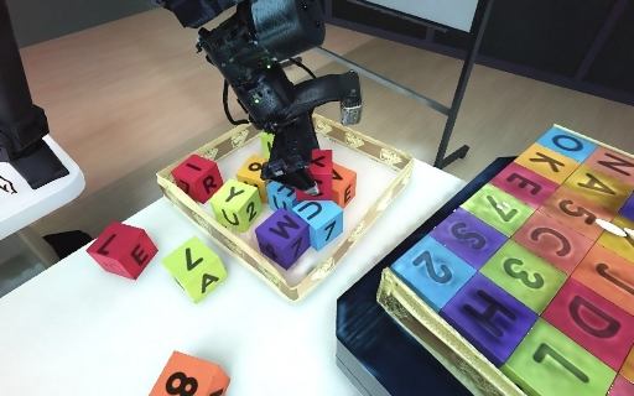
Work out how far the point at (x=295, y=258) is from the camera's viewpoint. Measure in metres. 0.431
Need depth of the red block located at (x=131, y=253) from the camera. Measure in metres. 0.413
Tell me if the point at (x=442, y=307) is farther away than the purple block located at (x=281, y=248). No.
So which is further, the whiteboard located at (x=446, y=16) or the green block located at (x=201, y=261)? whiteboard
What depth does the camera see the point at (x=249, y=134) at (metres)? 0.616
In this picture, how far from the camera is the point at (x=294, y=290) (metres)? 0.376
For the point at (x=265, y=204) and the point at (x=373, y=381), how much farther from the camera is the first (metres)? 0.247
